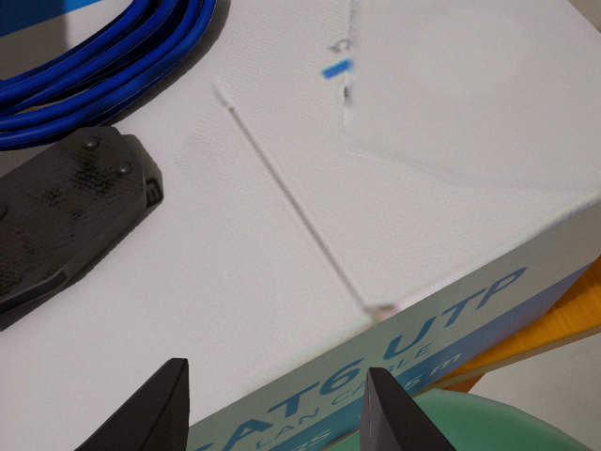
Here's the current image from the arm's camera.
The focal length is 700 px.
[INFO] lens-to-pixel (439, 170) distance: 13.0 in
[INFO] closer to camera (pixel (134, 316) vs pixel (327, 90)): pixel (134, 316)
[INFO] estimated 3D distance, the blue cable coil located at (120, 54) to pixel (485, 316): 9.9 in
